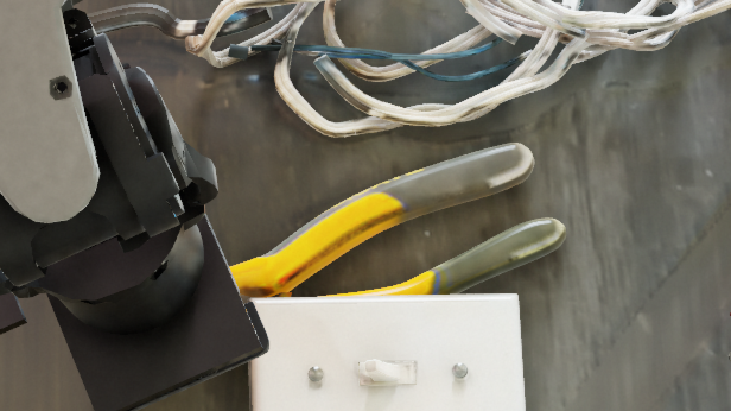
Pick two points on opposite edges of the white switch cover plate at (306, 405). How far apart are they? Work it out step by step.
Real size: about 11.5 cm
Opposite edges: (249, 380), (523, 374)
Size in pixels = sqrt((523 - 249)^2 + (380 - 374)^2) = 274 px
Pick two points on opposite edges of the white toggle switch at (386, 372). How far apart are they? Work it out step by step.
Real size: about 2.4 cm
Opposite edges: (358, 372), (415, 372)
Size in pixels = 415 - 358 = 57 px
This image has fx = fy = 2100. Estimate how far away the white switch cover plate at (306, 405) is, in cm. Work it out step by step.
Depth = focal length * real size / size in pixels = 2100 * 11.5 / 274 = 88.1 cm
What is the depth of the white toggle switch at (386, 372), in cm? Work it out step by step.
Depth = focal length * real size / size in pixels = 2100 * 2.4 / 57 = 88.4 cm
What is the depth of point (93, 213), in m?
0.639
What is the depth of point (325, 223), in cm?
90.2
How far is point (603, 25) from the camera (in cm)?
90.5
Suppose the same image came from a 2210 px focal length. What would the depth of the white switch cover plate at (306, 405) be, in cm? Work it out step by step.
Depth = focal length * real size / size in pixels = 2210 * 11.5 / 274 = 92.8 cm
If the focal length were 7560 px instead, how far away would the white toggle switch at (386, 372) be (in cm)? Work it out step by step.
Depth = focal length * real size / size in pixels = 7560 * 2.4 / 57 = 318.3 cm
